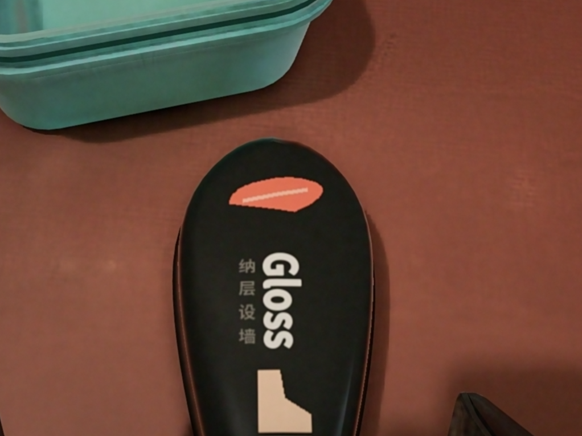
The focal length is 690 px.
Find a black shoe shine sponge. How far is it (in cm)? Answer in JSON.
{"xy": [296, 354], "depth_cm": 16.4}
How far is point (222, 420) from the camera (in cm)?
16.0
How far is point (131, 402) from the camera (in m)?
0.195
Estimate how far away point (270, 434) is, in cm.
15.7
